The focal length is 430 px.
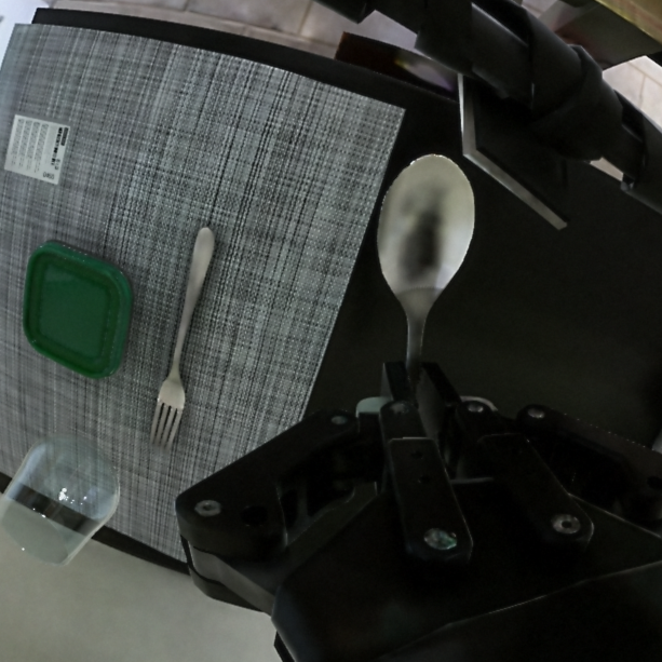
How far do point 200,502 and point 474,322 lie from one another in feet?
0.86

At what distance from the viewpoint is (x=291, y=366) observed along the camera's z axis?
31.9 centimetres

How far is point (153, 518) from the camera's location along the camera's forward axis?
1.229 feet

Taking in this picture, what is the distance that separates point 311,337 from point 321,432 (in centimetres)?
20.0

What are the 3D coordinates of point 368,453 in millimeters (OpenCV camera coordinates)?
(10, 35, 120)

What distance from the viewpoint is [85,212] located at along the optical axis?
0.920 feet

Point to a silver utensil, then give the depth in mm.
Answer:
(426, 220), 151 mm

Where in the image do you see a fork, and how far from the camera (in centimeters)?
(176, 399), 32.7 centimeters

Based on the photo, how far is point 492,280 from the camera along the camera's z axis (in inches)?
11.64

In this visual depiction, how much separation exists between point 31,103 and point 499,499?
382 millimetres

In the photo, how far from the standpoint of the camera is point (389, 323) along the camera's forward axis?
307mm

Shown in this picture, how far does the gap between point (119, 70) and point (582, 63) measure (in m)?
0.32

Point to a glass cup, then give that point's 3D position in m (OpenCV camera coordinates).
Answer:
(75,500), at (-0.192, 0.132, 0.274)

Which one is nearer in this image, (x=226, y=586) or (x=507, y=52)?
(x=507, y=52)

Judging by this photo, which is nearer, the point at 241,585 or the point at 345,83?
the point at 241,585

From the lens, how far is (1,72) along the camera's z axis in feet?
0.79

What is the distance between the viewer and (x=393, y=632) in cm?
5.7

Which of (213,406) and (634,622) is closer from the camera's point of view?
(634,622)

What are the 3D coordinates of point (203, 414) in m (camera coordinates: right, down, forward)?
(-0.102, 0.067, 0.334)

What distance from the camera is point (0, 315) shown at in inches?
12.22
